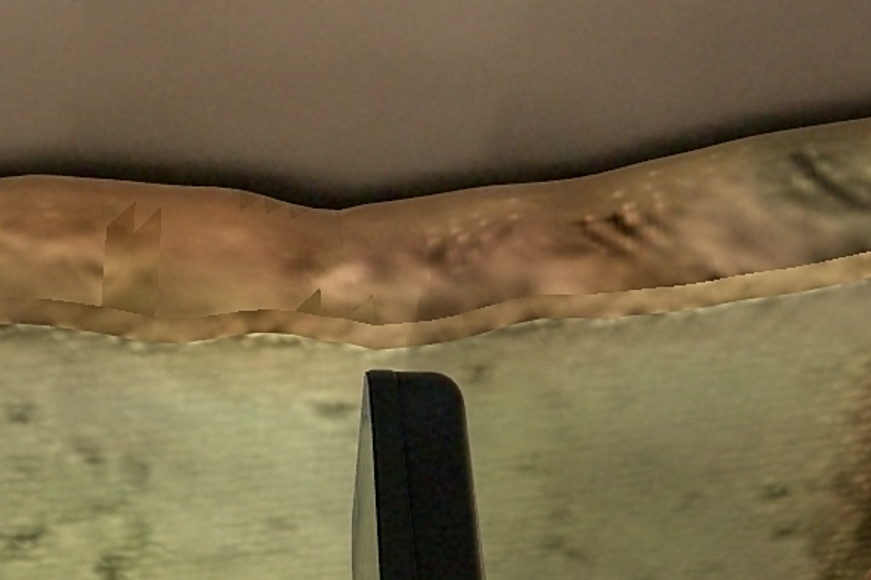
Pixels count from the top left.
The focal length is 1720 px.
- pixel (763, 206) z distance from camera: 13.3 cm.
